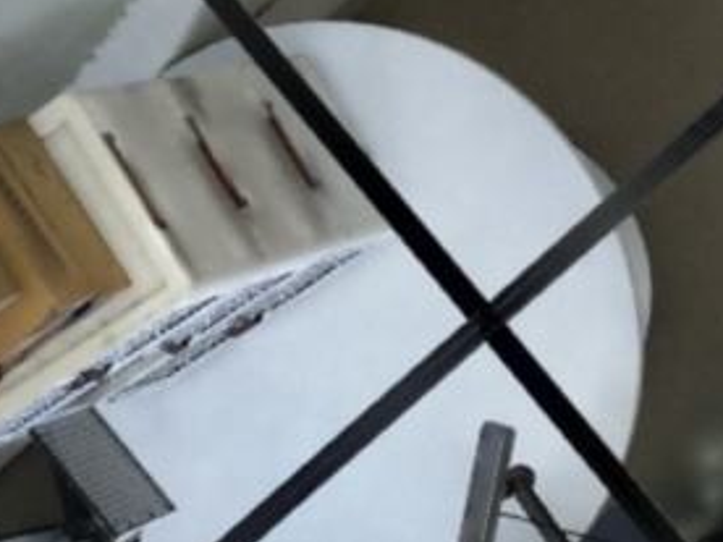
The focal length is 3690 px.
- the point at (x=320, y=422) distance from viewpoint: 5.28m
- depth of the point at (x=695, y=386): 5.84m
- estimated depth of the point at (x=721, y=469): 5.84m
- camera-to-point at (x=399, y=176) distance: 5.20m
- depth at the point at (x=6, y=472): 6.26m
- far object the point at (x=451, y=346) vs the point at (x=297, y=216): the point at (x=297, y=216)
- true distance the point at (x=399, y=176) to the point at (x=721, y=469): 0.94m
